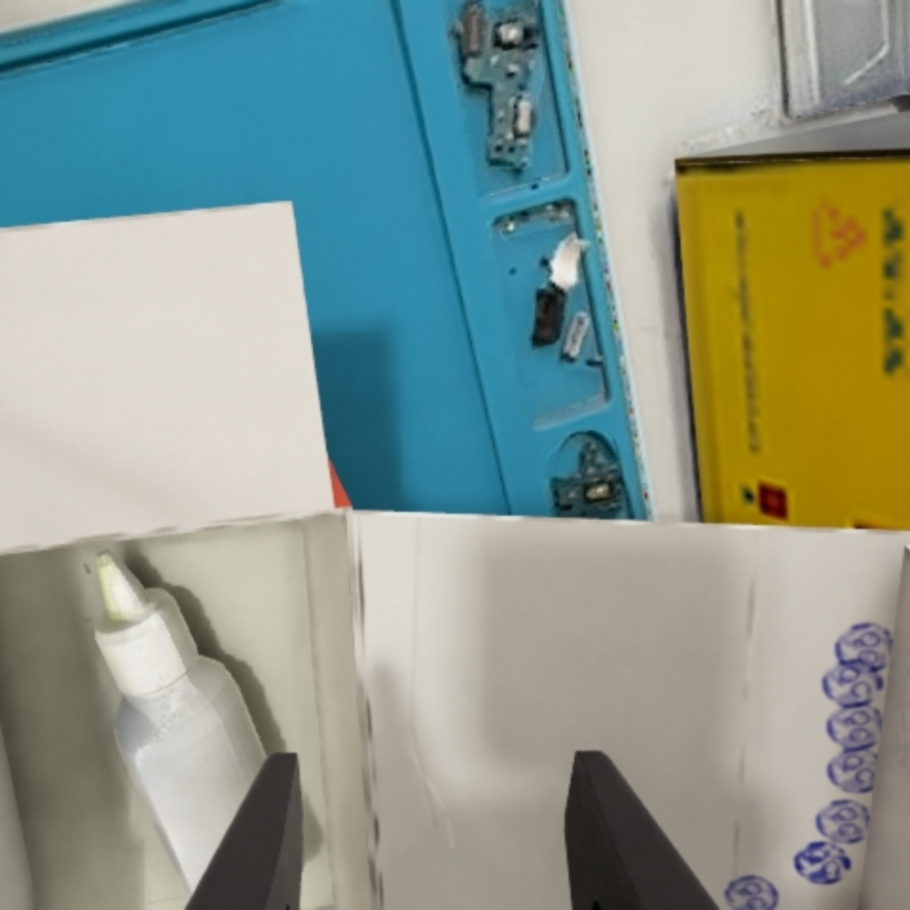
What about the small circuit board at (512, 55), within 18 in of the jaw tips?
Yep.
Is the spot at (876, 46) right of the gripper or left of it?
Right.
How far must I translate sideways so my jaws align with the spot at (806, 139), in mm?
Right: 100 mm.
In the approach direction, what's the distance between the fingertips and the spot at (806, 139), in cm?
17.3 cm.
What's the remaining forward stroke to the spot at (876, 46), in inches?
8.2 in.
